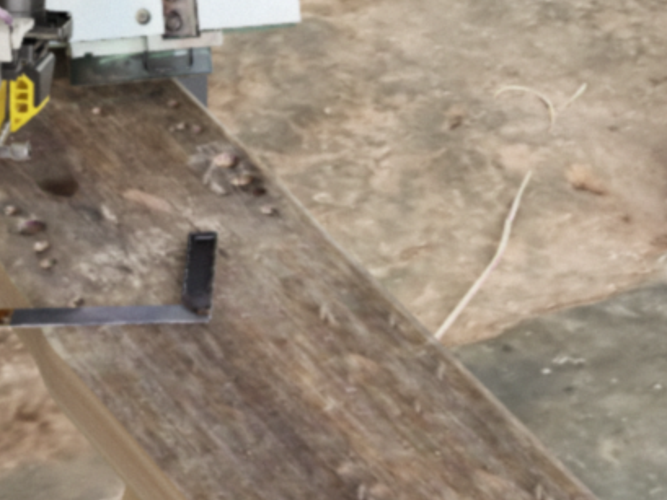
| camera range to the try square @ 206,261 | 9 feet |
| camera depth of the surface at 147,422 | 9 feet |
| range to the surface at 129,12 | 10 feet |
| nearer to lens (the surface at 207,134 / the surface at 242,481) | the surface at 242,481 |
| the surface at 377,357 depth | 9 feet |
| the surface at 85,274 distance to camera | 9 feet |
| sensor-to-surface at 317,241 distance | 9 feet |
